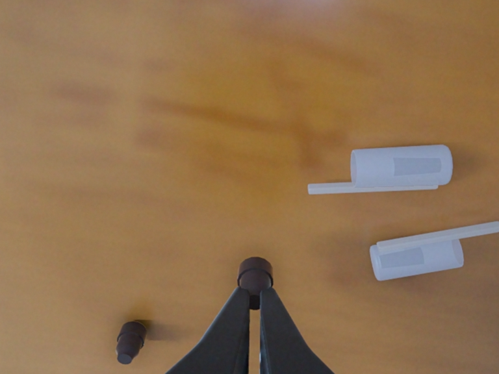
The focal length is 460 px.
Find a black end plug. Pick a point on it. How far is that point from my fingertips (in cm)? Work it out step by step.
Where the fingertips would meet: at (255, 305), depth ≈ 11.6 cm
Black end plug: at (253, 276), depth ≈ 11.1 cm
Forward = object depth - fingertip depth = 11.1 - 11.6 = -0.5 cm
Right of the fingertips ≈ 0.0 cm
Down from the fingertips ≈ -0.8 cm
Distance = √(forward² + right² + down²) = √((-0.5)² + 0.0² + (-0.8)²) = 0.9 cm
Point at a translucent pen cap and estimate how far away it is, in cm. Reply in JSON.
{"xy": [414, 160], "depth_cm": 11.5}
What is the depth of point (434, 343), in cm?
15.7
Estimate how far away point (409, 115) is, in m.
0.119
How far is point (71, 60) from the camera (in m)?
0.115
